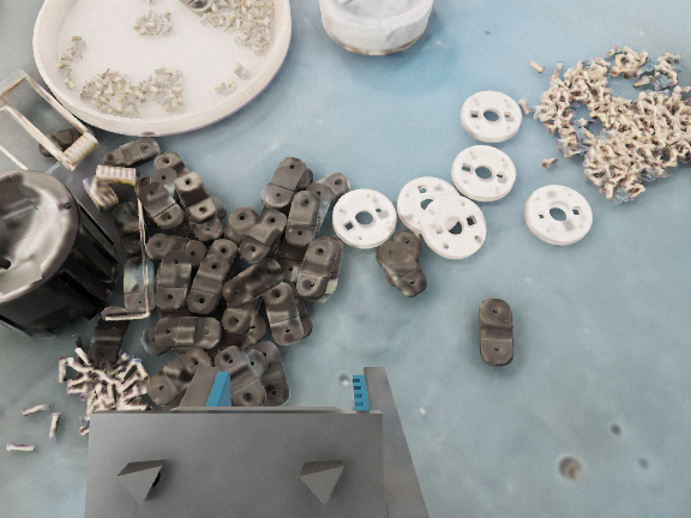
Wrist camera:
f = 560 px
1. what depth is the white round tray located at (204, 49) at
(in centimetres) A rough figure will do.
Close to 26 cm.
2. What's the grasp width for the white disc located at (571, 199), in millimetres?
Looks like 25 mm.
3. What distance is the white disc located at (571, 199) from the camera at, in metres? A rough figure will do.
I'd say 0.22 m.
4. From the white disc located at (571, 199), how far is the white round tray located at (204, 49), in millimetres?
Roughly 175 mm in a straight line.
